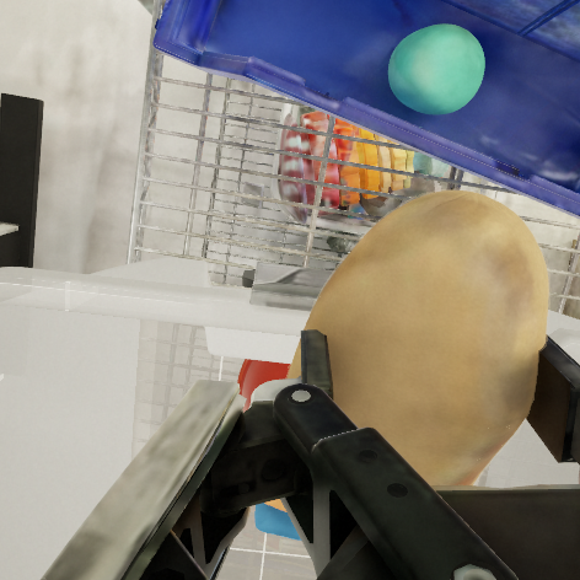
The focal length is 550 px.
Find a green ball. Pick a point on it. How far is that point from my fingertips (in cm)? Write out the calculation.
Where the fingertips would meet: at (414, 352), depth ≈ 16.7 cm
Green ball: at (446, 71), depth ≈ 37.4 cm
Ahead = object depth - fingertip depth = 37.4 - 16.7 = 20.7 cm
Right of the fingertips ≈ 7.4 cm
Down from the fingertips ≈ -16.8 cm
Total distance = √(ahead² + right² + down²) = √(20.7² + 7.4² + (-16.8)²) = 27.7 cm
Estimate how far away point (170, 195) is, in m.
1.167
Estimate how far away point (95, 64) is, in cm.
110.7
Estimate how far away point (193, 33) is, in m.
0.397
